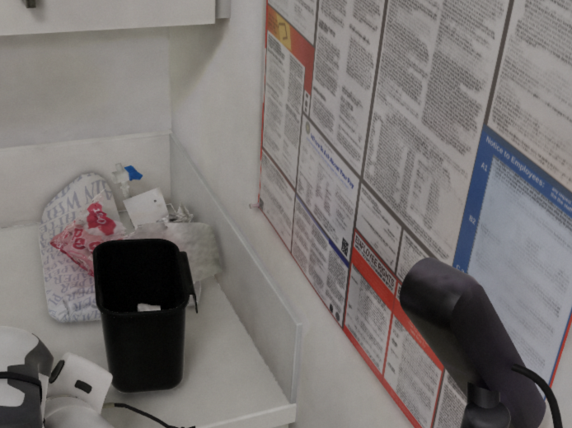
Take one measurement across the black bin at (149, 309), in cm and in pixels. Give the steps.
Real size ≈ 23.7 cm
Edge pixels: (140, 238), (154, 391)
Size in pixels = √((154 − 140)² + (391 − 238)²) = 154 px
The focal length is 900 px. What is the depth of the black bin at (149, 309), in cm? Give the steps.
Depth = focal length × real size / size in pixels = 900 × 23.7 / 154 = 138.5 cm
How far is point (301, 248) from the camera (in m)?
1.201
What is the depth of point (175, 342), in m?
1.285
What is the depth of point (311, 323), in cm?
123.9
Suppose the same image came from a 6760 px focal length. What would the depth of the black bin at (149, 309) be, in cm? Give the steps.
Depth = focal length × real size / size in pixels = 6760 × 23.7 / 154 = 1040.3 cm
